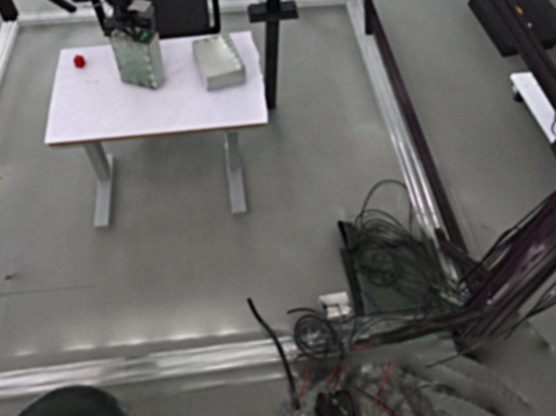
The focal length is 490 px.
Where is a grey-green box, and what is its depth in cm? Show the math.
Position in the image: (139, 68)
Opposite edges: (116, 63), (161, 55)
Size in pixels = √((161 - 116)² + (63 - 55)²) = 46 px
True size ≈ 17.1 cm
Distance = focal length × true size / size in pixels = 490 × 17.1 / 46 = 182.2 cm
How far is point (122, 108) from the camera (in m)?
1.817
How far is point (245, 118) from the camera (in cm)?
176.0
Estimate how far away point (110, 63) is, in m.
1.971
